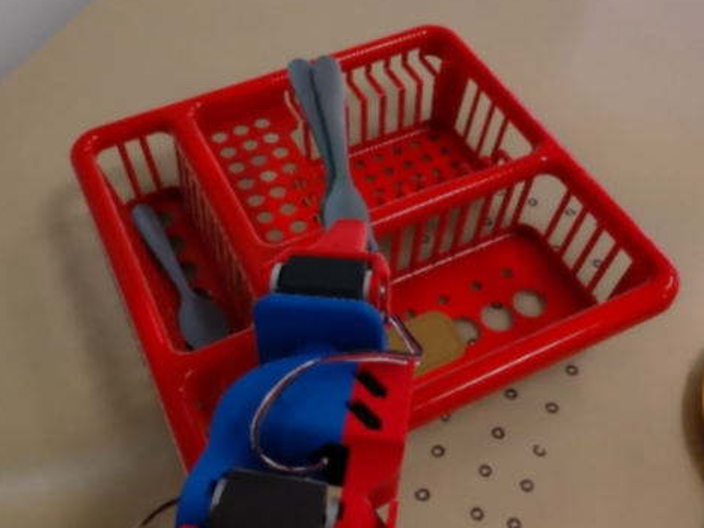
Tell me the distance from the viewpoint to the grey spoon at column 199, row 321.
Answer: around 0.452 m
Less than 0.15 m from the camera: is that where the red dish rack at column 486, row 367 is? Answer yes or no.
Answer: no
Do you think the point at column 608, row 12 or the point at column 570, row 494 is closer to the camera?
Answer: the point at column 570, row 494
